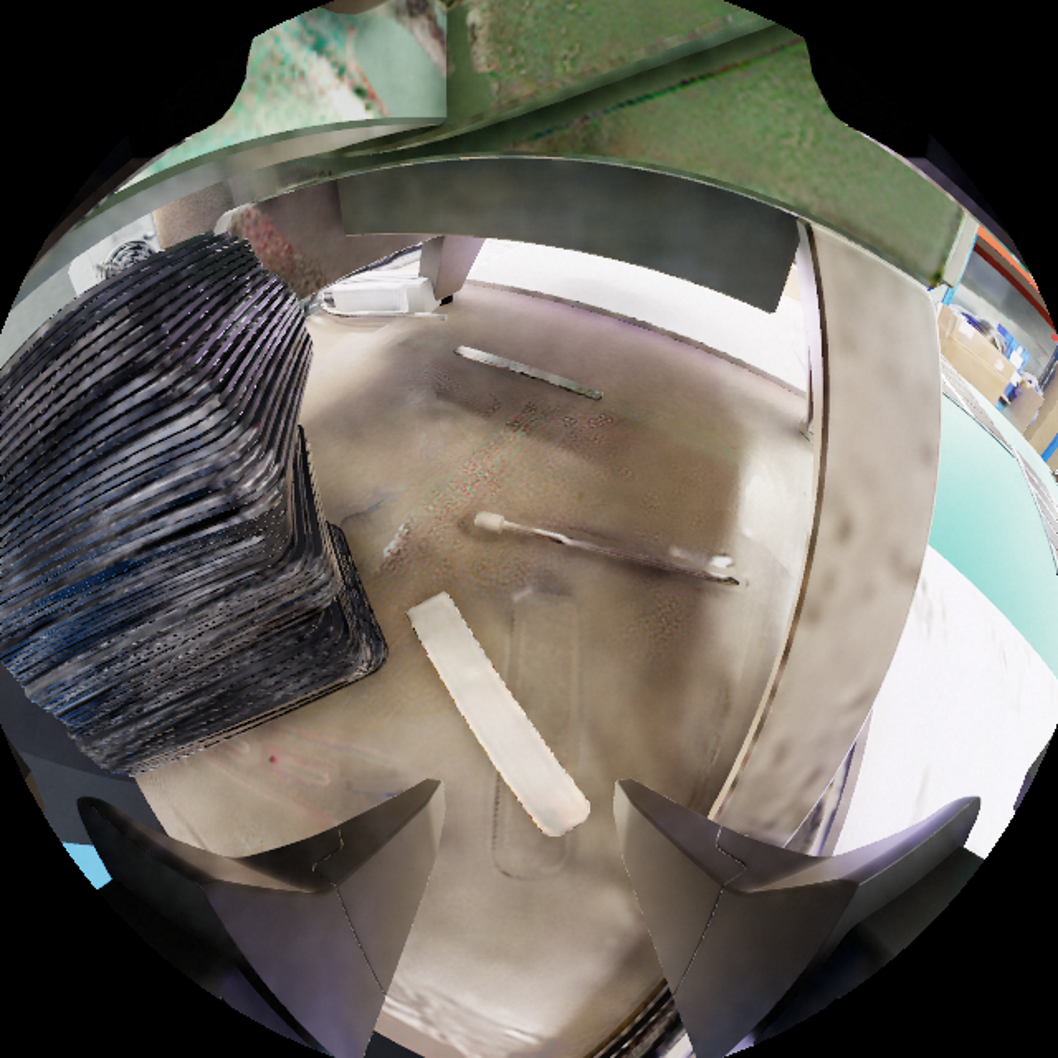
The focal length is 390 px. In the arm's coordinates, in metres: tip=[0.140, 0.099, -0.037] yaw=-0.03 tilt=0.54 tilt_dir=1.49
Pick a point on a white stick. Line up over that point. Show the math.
White stick: at (470, 695)
Where the gripper would land: (526, 795)
Gap right in the image: about -0.018 m
Gap up in the image: about 0.033 m
Image right, in the arm's axes = (cos(yaw), sin(yaw)) = (cos(-0.03), sin(-0.03)) = (1.000, -0.030)
Image up, in the arm's axes = (-sin(yaw), cos(yaw)) = (0.030, 1.000)
Move = gap right * image right + gap up * image up = -0.018 * (1.000, -0.030) + 0.033 * (0.030, 1.000) = (-0.017, 0.034) m
Goal = tip + move = (0.140, 0.099) + (-0.017, 0.034) = (0.123, 0.133) m
Length of the move = sqrt((-0.017)^2 + 0.034^2) = 0.038 m
Lined up before moving (within 0.02 m)? 0.038 >= 0.02, so no
